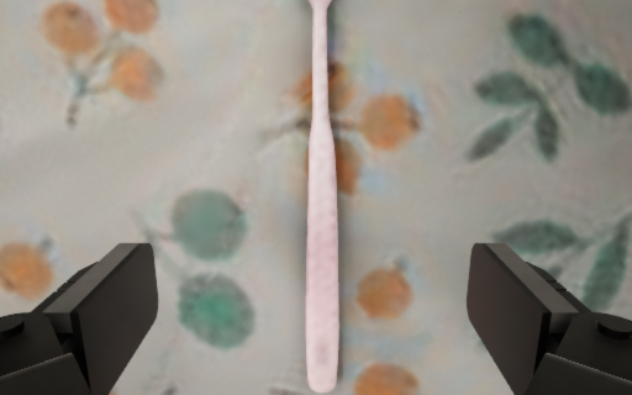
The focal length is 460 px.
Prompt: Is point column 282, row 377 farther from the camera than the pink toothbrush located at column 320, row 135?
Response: yes

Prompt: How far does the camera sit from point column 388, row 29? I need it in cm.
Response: roughly 16.3 cm

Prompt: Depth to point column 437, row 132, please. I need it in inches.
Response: roughly 6.8 in

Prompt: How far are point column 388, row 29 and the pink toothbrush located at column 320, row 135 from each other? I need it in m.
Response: roughly 0.045 m

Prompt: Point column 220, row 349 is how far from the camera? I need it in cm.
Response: roughly 20.0 cm

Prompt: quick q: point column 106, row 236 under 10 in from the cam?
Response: yes

